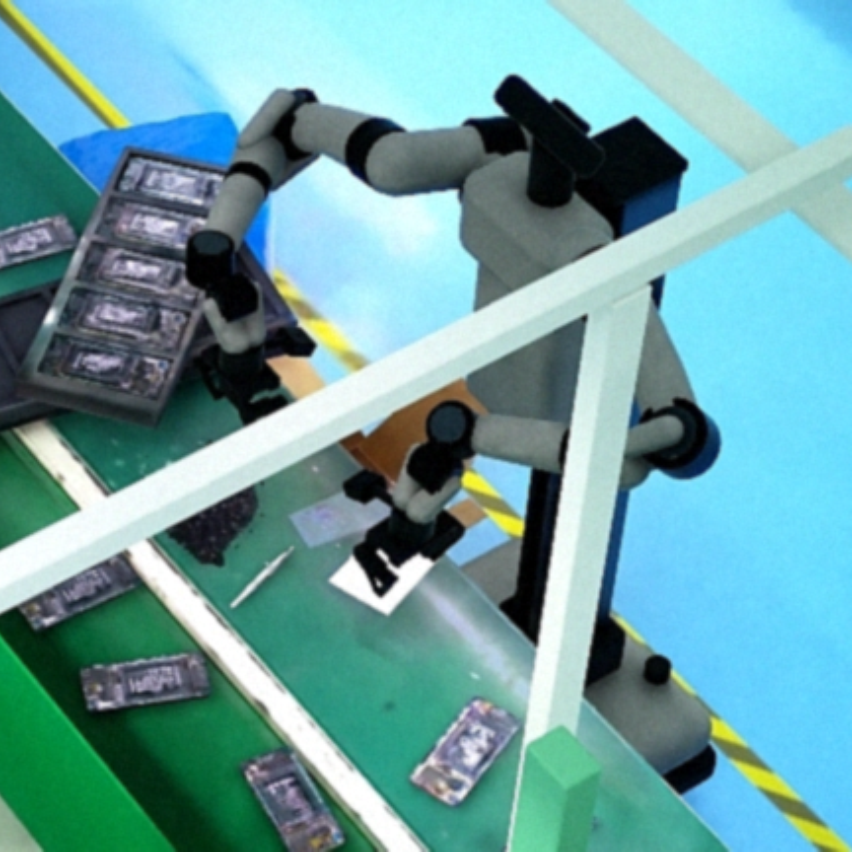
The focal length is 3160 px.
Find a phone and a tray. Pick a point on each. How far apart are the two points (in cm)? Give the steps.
Phone: at (450, 762), depth ≈ 403.1 cm
Tray: at (91, 399), depth ≈ 433.8 cm
Gap across the image ≈ 65.8 cm
Depth gap = 433.8 − 403.1 = 30.7 cm
Total distance = √(gap across the image² + depth gap²) = √(65.8² + 30.7²) = 72.6 cm
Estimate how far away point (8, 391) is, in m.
4.399
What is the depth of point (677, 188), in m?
4.087
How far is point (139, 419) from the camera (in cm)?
433.5
